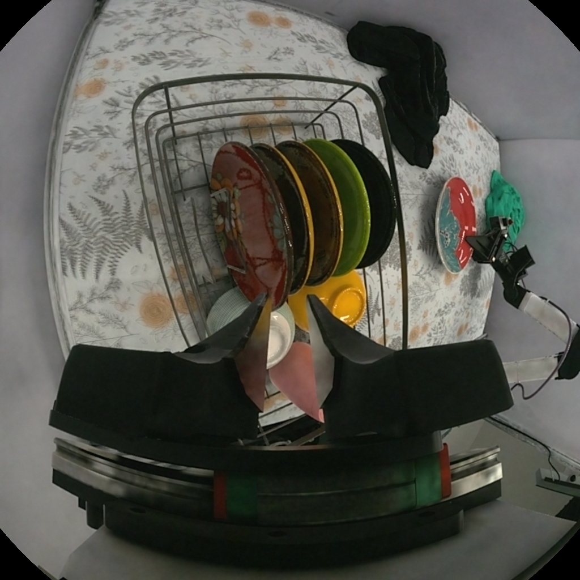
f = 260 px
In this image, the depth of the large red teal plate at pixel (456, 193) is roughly 468 mm.
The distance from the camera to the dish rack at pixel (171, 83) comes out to 141 mm.
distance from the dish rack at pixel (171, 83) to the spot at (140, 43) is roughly 192 mm
